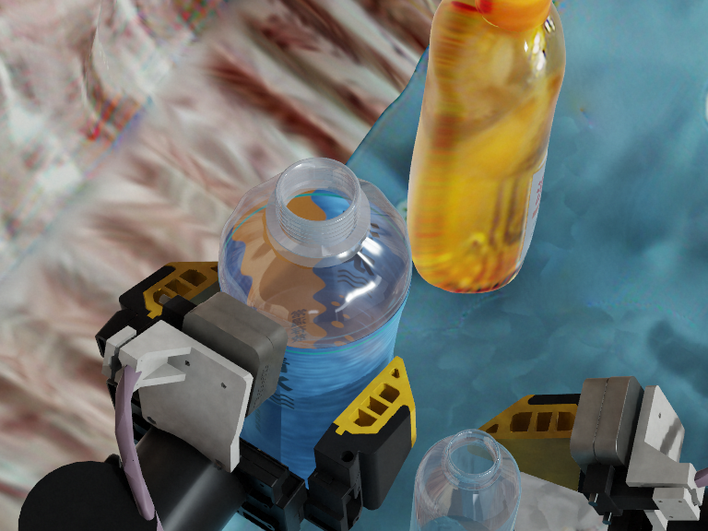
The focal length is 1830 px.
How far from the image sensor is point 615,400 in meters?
0.813

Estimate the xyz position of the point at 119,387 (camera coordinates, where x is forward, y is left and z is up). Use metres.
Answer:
(0.779, 0.100, -0.052)

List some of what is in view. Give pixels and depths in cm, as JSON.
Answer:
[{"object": "yellow dish soap bottle", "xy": [513, 80], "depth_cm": 90.0}]

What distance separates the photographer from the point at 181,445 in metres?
0.844

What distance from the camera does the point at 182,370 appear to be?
80.7 cm

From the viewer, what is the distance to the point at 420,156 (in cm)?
98.9

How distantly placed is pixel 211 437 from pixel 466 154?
21.9 cm

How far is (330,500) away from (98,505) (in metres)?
0.141

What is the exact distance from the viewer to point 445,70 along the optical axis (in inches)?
35.87

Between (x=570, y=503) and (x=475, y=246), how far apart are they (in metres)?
0.151

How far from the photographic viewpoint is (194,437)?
2.731 feet

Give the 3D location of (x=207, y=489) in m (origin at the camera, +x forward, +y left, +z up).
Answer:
(0.840, 0.067, -0.103)

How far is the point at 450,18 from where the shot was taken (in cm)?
91.5

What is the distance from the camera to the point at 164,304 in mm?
816

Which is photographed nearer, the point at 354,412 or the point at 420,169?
the point at 354,412

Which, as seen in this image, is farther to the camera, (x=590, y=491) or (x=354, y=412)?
(x=354, y=412)

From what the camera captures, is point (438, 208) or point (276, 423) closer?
point (276, 423)

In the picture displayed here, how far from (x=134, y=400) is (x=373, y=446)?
11.6cm
